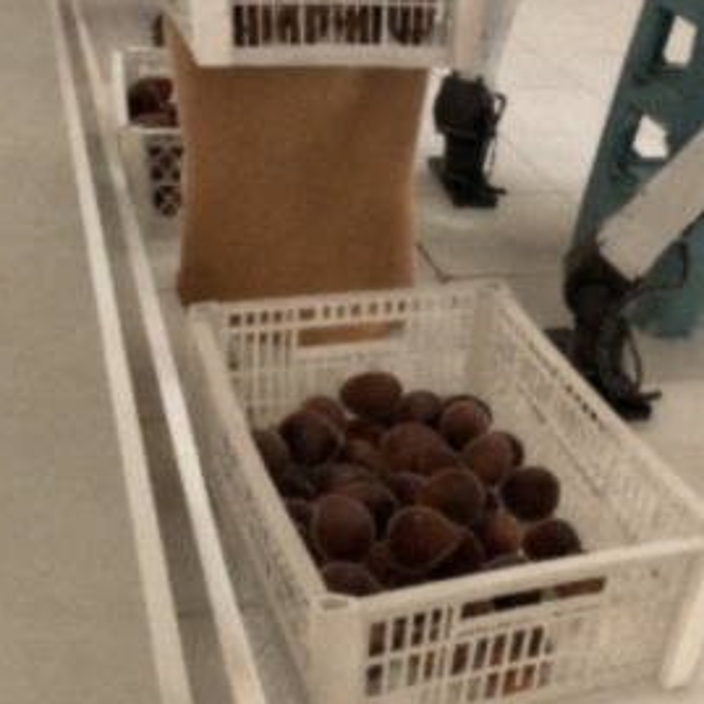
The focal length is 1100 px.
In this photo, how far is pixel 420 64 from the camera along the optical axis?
1.105 meters

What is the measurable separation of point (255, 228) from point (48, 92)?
0.981 metres

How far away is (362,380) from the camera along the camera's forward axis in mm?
1039

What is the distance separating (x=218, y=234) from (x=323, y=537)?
50.5cm

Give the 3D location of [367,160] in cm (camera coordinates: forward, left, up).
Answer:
(121.2, -2.0, 19.6)

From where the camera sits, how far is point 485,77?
5.516ft

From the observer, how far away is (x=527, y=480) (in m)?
0.950

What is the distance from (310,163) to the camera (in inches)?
46.96

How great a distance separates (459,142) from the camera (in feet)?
5.670

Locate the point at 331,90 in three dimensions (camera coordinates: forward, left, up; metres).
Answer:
(1.154, 0.017, 0.253)

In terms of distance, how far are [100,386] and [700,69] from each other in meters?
0.742

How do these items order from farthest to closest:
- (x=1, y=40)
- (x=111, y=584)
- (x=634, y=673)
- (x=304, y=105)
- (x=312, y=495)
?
(x=1, y=40), (x=304, y=105), (x=312, y=495), (x=111, y=584), (x=634, y=673)

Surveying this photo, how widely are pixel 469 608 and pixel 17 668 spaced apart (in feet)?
1.089

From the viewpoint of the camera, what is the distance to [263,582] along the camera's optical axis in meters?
0.890

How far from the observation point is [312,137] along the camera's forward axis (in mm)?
1178

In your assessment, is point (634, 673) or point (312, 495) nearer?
point (634, 673)

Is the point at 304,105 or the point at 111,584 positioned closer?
the point at 111,584

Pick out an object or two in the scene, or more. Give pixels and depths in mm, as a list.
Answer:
- white crate [590,668]: 772 mm
- brown nut [532,488]: 947 mm
